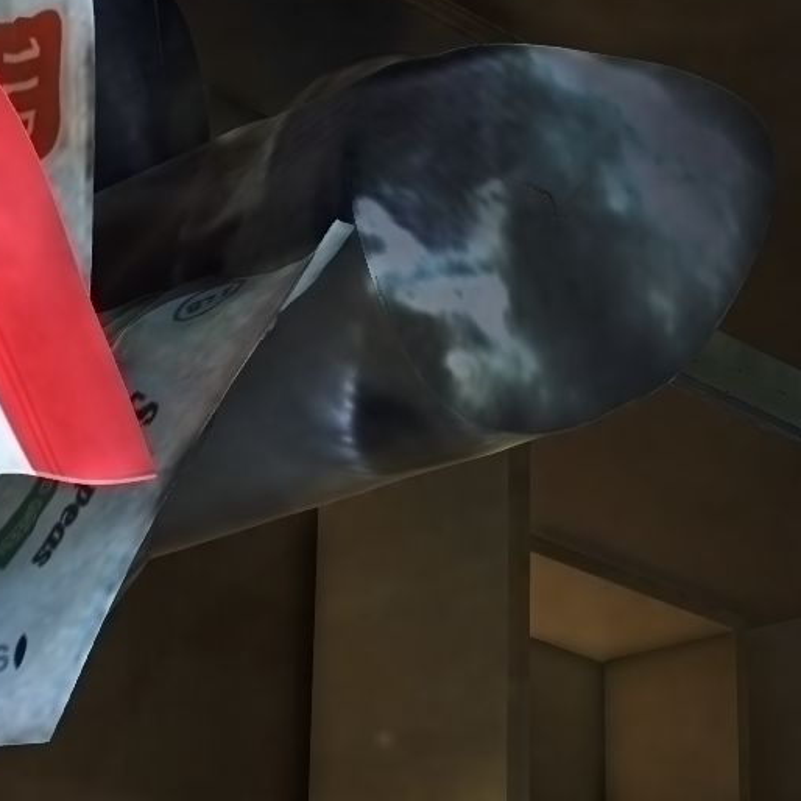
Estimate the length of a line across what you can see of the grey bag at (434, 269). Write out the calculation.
Physical size ≈ 11.0 cm
Opposite edges: (374, 71), (490, 453)
Size in pixels = √((490 - 374)² + (453 - 71)²) = 399 px
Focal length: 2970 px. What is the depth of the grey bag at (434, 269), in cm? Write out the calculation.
Depth = focal length × physical size / size in pixels = 2970 × 11.0 / 399 = 81.9 cm
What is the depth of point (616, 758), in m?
1.636
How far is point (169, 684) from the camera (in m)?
0.955
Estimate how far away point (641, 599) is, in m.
1.561
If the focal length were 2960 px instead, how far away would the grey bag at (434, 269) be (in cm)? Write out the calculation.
Depth = focal length × physical size / size in pixels = 2960 × 11.0 / 399 = 81.6 cm
